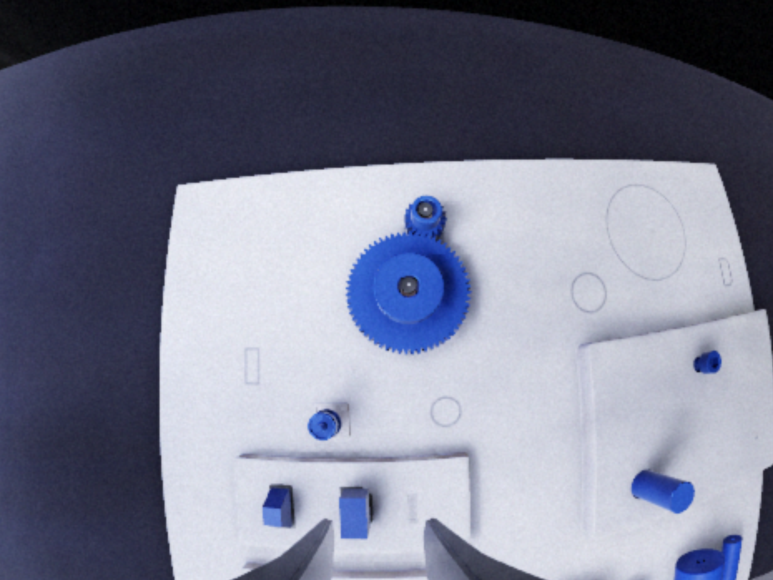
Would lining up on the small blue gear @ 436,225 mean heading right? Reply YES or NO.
YES

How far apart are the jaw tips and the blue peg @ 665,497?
135 mm

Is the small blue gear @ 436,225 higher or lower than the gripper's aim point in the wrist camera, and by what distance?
57 mm up

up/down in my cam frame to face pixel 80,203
up

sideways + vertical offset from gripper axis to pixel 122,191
182 mm to the left, then 71 mm up

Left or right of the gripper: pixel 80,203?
left

